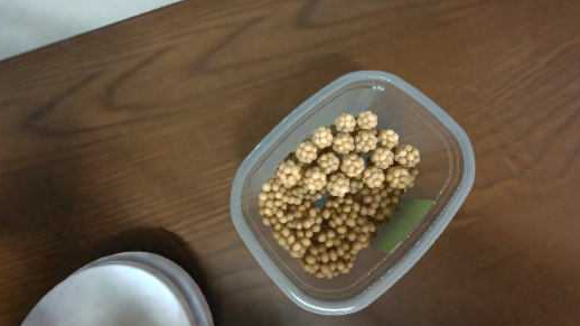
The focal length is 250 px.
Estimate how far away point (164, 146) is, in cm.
25.7
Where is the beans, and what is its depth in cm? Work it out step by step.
Location: (327, 262)
Opposite edges: (316, 275), (339, 238)
Size in the image = sqrt((339 - 316)^2 + (275 - 238)^2) = 44 px
Physical size ≈ 3.0 cm
Depth = focal length * physical size / size in the image = 250 * 3.0 / 44 = 17.0 cm
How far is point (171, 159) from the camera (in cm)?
25.2
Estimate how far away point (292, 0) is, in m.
0.31
